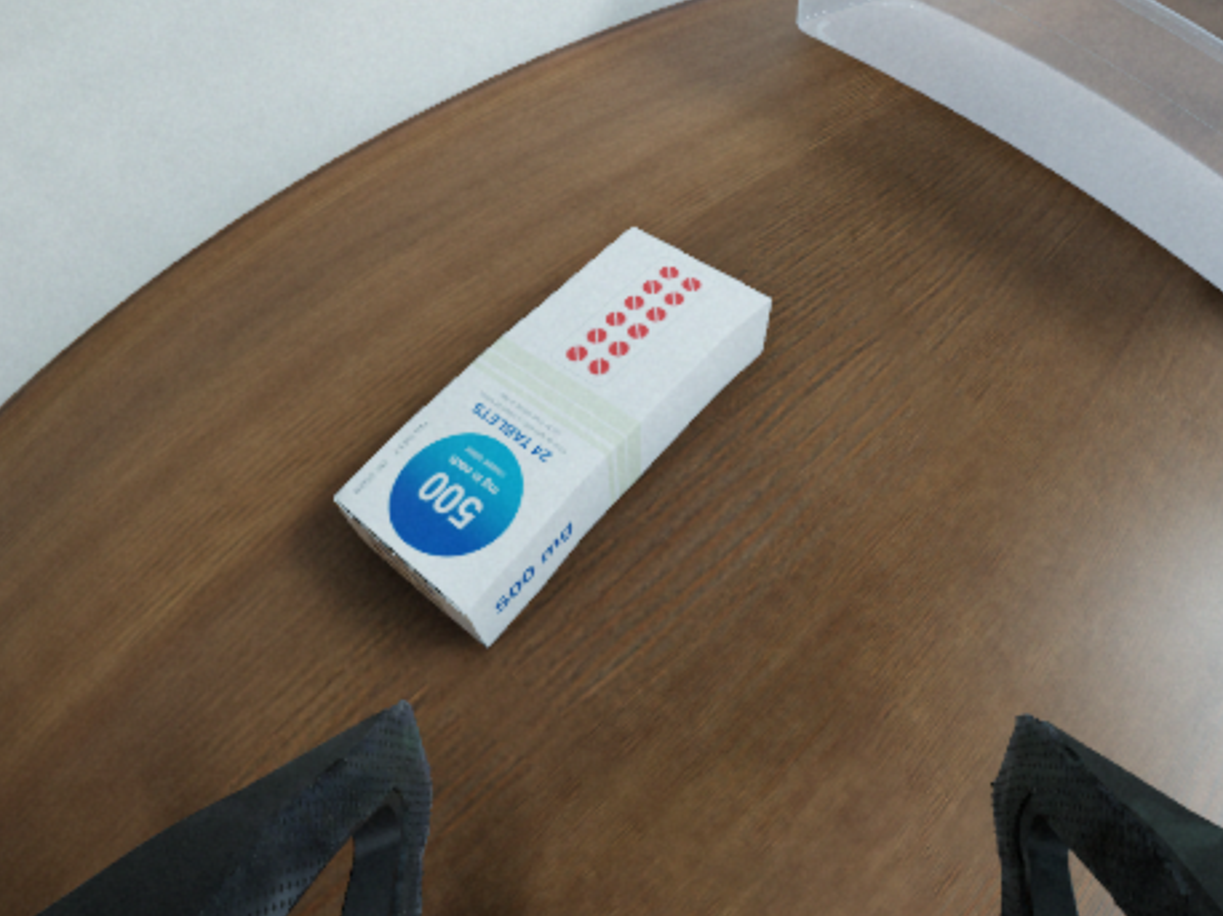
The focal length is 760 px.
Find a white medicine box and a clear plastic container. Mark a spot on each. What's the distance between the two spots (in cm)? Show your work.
White medicine box: at (575, 452), depth ≈ 17.9 cm
Clear plastic container: at (1192, 121), depth ≈ 23.2 cm
Gap in the image plane ≈ 25.9 cm
Depth gap = 23.2 − 17.9 = 5.3 cm
Distance = √(gap in the image plane² + depth gap²) = √(25.9² + 5.3²) = 26.4 cm
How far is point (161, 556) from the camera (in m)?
0.182
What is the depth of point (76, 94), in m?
0.164
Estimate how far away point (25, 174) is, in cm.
16.4
